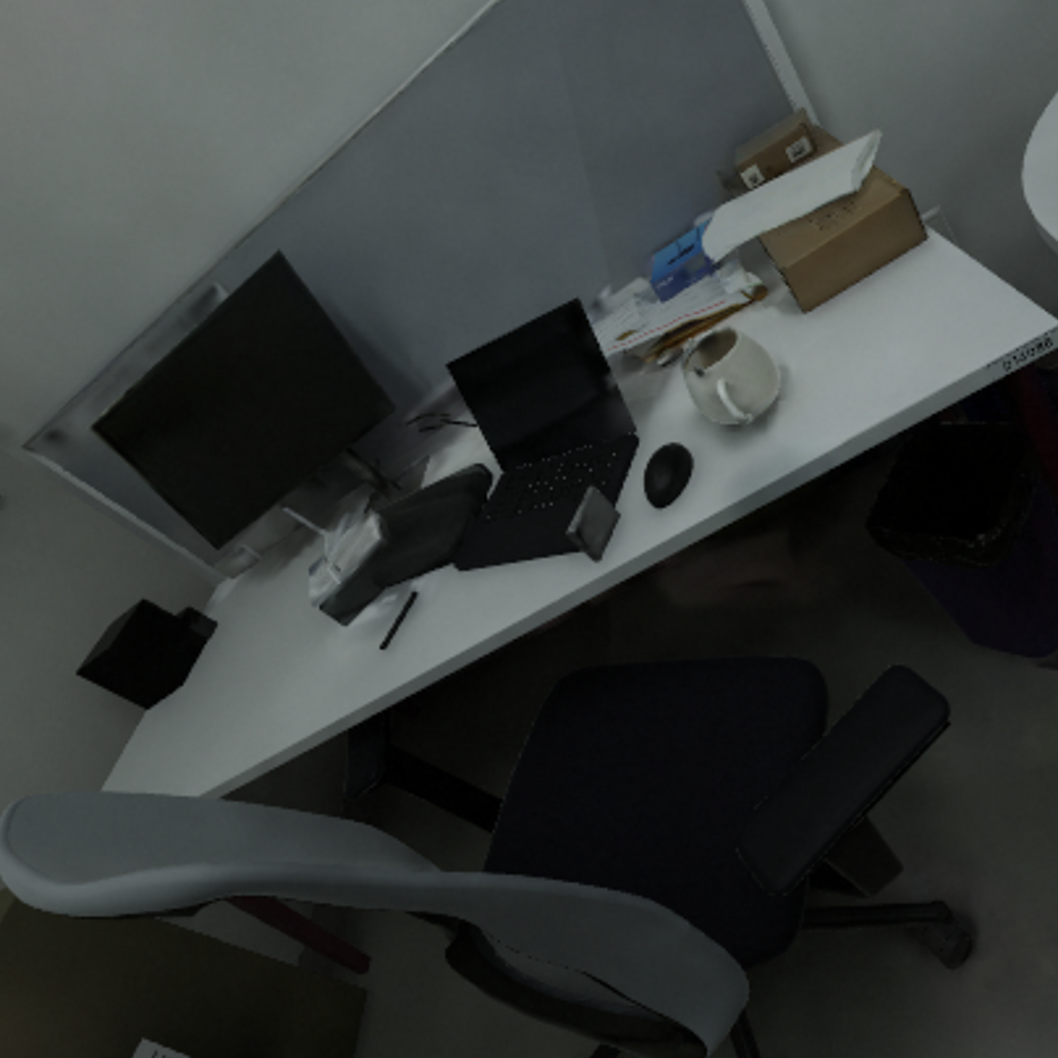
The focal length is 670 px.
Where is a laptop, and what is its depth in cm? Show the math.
Pixel: (514, 383)
Endpoints: (538, 316), (548, 557)
Size in pixels = √((548 - 538)² + (557 - 316)²) = 241 px
Physical size ≈ 36.1 cm
Distance = focal length · physical size / size in pixels = 670 · 36.1 / 241 = 100.4 cm
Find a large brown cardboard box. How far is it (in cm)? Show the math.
Pixel: (831, 247)
Endpoints: (827, 205), (869, 274)
Size in pixels = √((869 - 827)² + (274 - 205)²) = 81 px
Physical size ≈ 11.8 cm
Distance = focal length · physical size / size in pixels = 670 · 11.8 / 81 = 97.6 cm
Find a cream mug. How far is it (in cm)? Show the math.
Pixel: (726, 370)
Endpoints: (690, 338), (762, 410)
Size in pixels = √((762 - 690)² + (410 - 338)²) = 102 px
Physical size ≈ 13.6 cm
Distance = focal length · physical size / size in pixels = 670 · 13.6 / 102 = 89.3 cm
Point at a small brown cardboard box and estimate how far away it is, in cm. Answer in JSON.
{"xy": [797, 140], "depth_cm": 110.5}
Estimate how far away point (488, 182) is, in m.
1.27
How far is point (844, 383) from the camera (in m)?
0.81
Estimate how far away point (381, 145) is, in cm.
122.4
